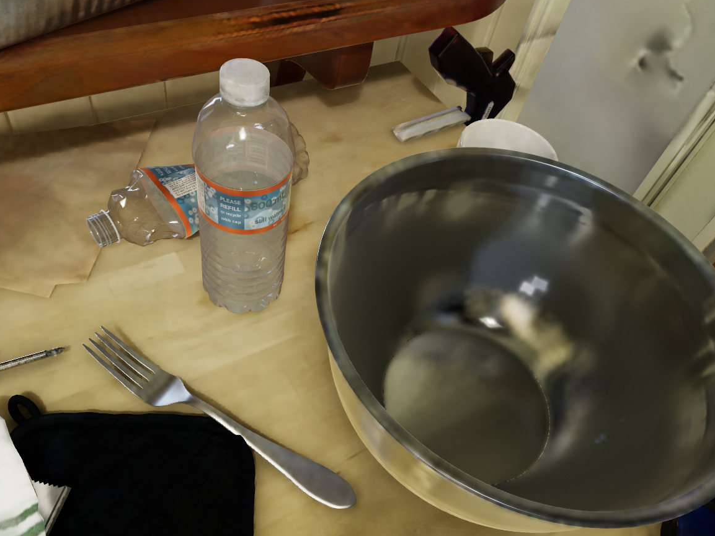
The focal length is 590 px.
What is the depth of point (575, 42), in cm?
188.0
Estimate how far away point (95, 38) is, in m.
0.400
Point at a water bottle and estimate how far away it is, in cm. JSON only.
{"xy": [237, 176], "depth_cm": 34.6}
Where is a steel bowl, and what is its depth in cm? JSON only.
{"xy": [496, 310], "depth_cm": 48.1}
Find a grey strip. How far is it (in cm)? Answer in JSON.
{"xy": [405, 133], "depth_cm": 62.9}
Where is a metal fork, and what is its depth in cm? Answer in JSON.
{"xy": [312, 480], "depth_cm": 38.5}
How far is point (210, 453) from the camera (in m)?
0.379
